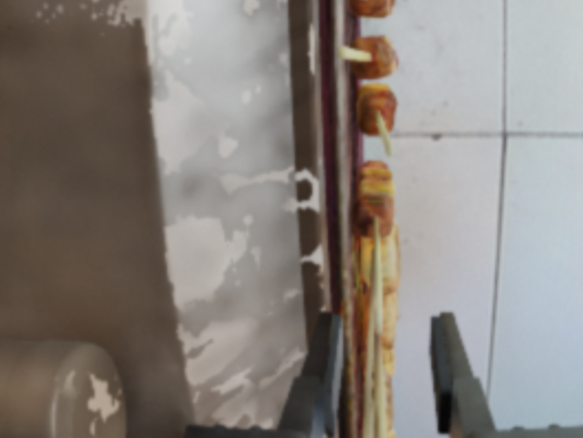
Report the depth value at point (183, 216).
24.0 centimetres

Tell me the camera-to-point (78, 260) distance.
24.6 centimetres

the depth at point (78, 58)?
22.1 centimetres

